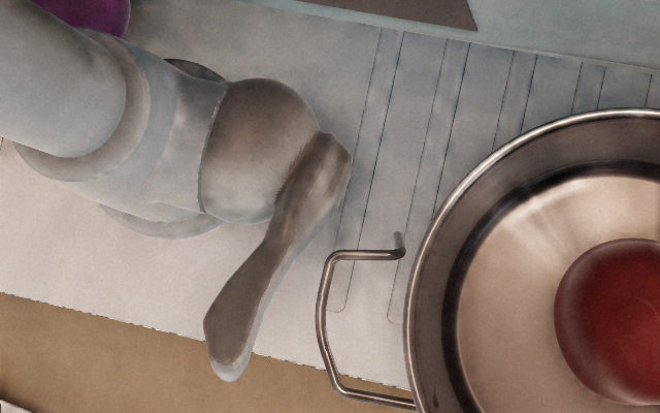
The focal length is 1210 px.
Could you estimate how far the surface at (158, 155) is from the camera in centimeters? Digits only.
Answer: 27.4
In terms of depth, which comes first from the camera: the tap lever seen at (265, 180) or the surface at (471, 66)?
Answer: tap lever seen at (265, 180)
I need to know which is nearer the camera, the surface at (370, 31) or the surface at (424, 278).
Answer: surface at (424, 278)
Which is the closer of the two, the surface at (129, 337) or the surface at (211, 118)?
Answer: surface at (211, 118)
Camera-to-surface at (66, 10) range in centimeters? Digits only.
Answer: 31.4
